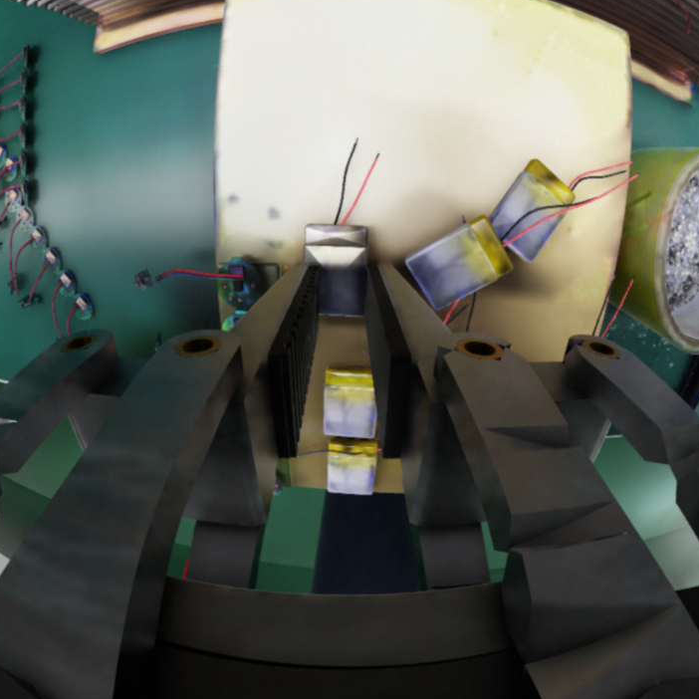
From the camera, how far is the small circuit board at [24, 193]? It's about 13.3 centimeters away.
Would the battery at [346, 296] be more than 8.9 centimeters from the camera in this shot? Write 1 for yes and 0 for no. 1
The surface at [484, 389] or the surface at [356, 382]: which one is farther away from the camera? That would be the surface at [356, 382].
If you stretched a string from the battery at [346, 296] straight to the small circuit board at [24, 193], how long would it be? About 20.0 centimeters, straight-line.
